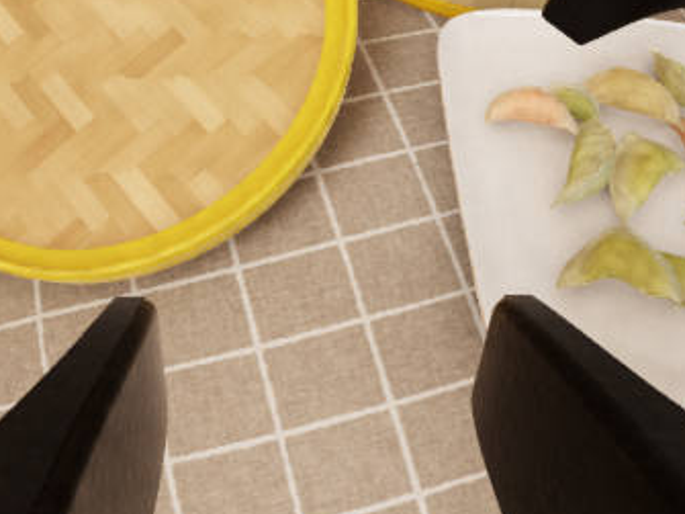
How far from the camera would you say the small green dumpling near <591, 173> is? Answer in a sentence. In camera coordinates, the small green dumpling near <591, 173> has a depth of 27.7 centimeters.
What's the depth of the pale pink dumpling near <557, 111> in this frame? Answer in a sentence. The pale pink dumpling near <557, 111> has a depth from the camera of 29.2 centimeters.
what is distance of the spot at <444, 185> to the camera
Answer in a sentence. The z-distance from the camera to the spot at <444, 185> is 30.7 centimeters.
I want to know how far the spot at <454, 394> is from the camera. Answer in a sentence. The distance from the camera to the spot at <454, 394> is 26.1 centimeters.
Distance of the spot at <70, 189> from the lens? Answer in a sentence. The spot at <70, 189> has a depth from the camera of 27.4 centimeters.
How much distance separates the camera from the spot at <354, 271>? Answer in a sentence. From the lens, the spot at <354, 271> is about 28.5 centimeters away.
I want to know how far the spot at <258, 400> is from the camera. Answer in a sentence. From the lens, the spot at <258, 400> is about 25.7 centimeters away.
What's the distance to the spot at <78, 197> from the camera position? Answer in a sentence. As far as I can tell, the spot at <78, 197> is 27.3 centimeters from the camera.
